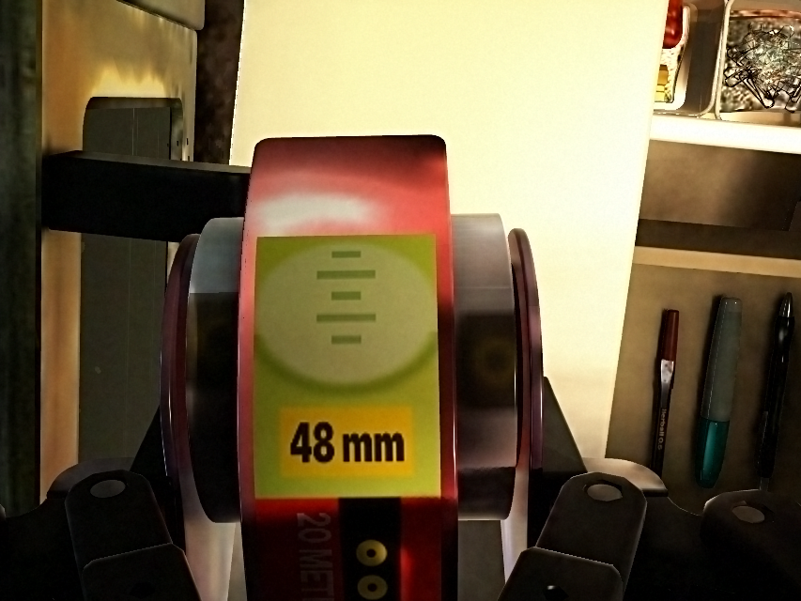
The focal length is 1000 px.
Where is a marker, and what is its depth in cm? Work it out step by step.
Position in the image: (713, 402)
Edges: (705, 488), (731, 296)
Size in pixels = √((731 - 705)² + (488 - 296)²) = 194 px
True size ≈ 13.8 cm
Distance from the camera = focal length × true size / size in pixels = 1000 × 13.8 / 194 = 71.1 cm
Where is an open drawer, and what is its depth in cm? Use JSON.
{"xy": [718, 129], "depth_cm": 52.4}
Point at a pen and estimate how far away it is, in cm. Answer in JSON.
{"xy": [662, 418], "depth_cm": 70.0}
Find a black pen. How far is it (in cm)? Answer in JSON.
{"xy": [787, 323], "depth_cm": 68.2}
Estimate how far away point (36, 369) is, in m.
0.223
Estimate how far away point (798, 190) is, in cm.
128.7
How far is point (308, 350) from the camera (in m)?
0.134
